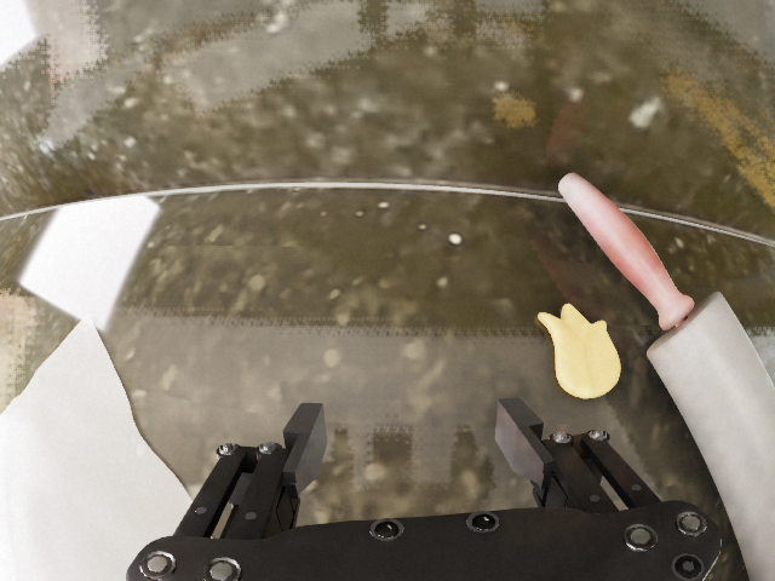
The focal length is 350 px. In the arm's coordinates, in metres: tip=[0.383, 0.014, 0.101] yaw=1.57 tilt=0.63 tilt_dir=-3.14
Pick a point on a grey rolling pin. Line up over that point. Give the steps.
Grey rolling pin: pixel (682, 356)
Spot straight below the gripper: (407, 438)
Gap right in the image ≈ 0.118 m
Gap up in the image ≈ 0.016 m
Image right, in the arm's axes = (cos(yaw), sin(yaw)) = (cos(1.57), sin(1.57)) = (0.001, 1.000)
Image up, in the arm's axes = (-sin(yaw), cos(yaw)) = (-1.000, 0.001)
Move = gap right × image right + gap up × image up = 0.118 × (0.001, 1.000) + 0.016 × (-1.000, 0.001) = (-0.016, 0.118) m
New position = tip + move = (0.383, 0.014) + (-0.016, 0.118) = (0.367, 0.132) m
Distance to move = √((-0.016)² + 0.118²) = 0.119 m
Lined up already (within 0.02 m)? 0.119 ≥ 0.02, so no
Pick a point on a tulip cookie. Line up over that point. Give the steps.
Tulip cookie: pixel (587, 370)
Spot straight below the gripper: (407, 438)
Gap right in the image ≈ 0.083 m
Gap up in the image ≈ 0.023 m
Image right, in the arm's axes = (cos(yaw), sin(yaw)) = (cos(1.57), sin(1.57)) = (0.001, 1.000)
Image up, in the arm's axes = (-sin(yaw), cos(yaw)) = (-1.000, 0.001)
Move = gap right × image right + gap up × image up = 0.083 × (0.001, 1.000) + 0.023 × (-1.000, 0.001) = (-0.023, 0.083) m
New position = tip + move = (0.383, 0.014) + (-0.023, 0.083) = (0.360, 0.097) m
Distance to move = √((-0.023)² + 0.083²) = 0.086 m
Lined up already (within 0.02 m)? 0.086 ≥ 0.02, so no
